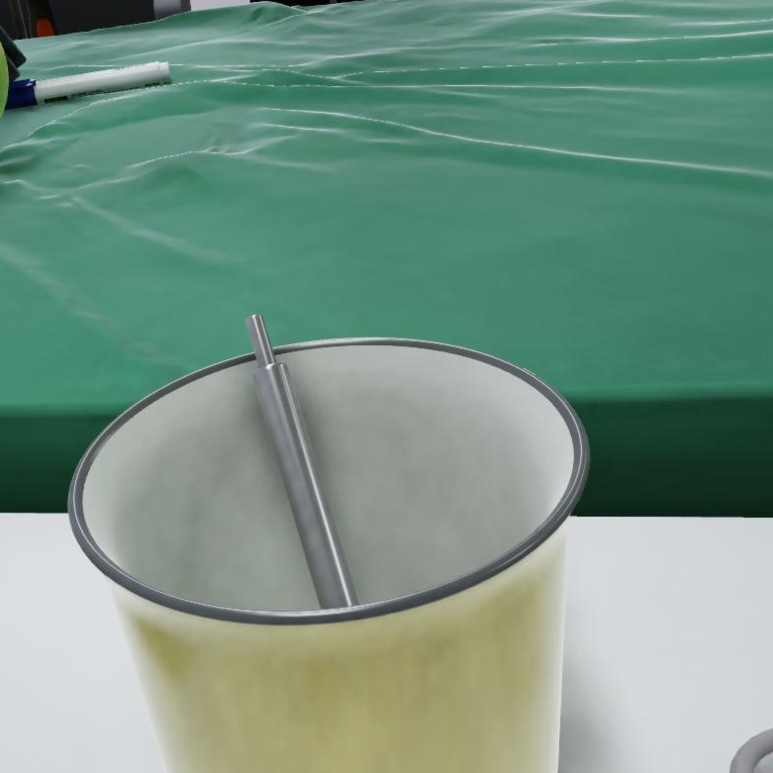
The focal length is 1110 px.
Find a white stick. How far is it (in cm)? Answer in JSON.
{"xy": [88, 81], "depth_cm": 76.1}
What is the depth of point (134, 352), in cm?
39.9
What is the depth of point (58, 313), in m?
0.439
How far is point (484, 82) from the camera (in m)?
0.657
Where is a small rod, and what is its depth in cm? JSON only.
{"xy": [338, 579], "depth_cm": 22.7}
